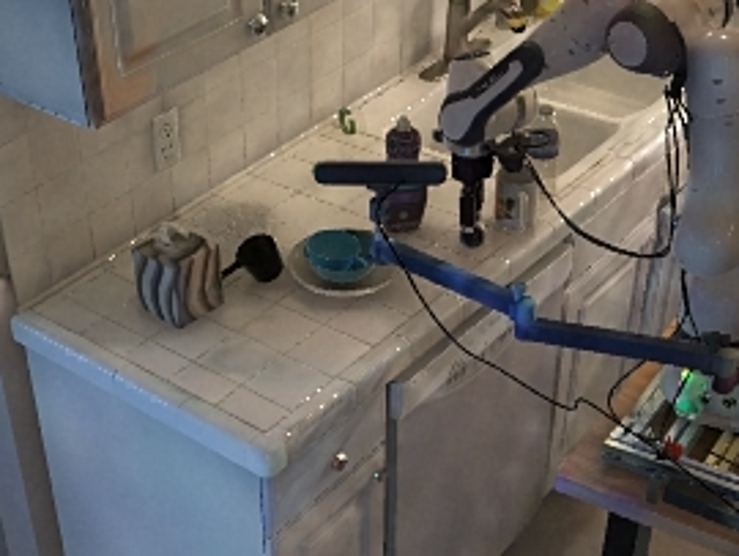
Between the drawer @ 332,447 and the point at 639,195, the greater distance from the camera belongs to the point at 639,195.
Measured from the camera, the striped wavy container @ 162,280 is 7.7 feet away.
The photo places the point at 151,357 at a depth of 7.6 feet.
